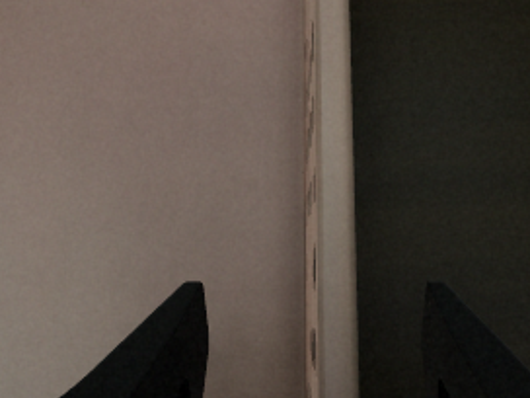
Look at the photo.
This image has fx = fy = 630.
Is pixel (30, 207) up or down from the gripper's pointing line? down
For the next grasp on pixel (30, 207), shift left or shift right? left
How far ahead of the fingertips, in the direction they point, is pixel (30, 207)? 0.073 m
